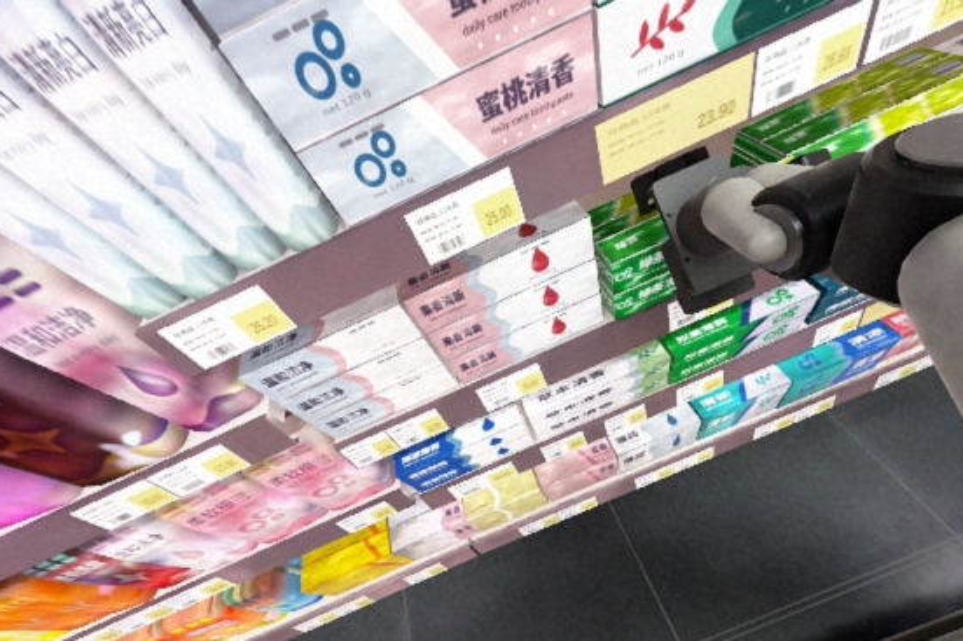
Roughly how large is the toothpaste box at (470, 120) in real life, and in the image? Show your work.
True span ≈ 19.7 cm
Endpoints: (323, 192), (593, 61)
Span in the image = √((593 - 323)² + (192 - 61)²) = 300 px
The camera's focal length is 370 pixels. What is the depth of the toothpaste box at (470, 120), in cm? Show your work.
Depth = focal length · true span / span in the image = 370 · 19.7 / 300 = 24.3 cm
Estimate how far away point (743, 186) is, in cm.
24.3
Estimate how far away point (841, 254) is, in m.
0.18
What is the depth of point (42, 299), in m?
0.26
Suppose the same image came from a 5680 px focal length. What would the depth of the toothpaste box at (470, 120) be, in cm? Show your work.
Depth = focal length · true span / span in the image = 5680 · 19.7 / 300 = 373.0 cm
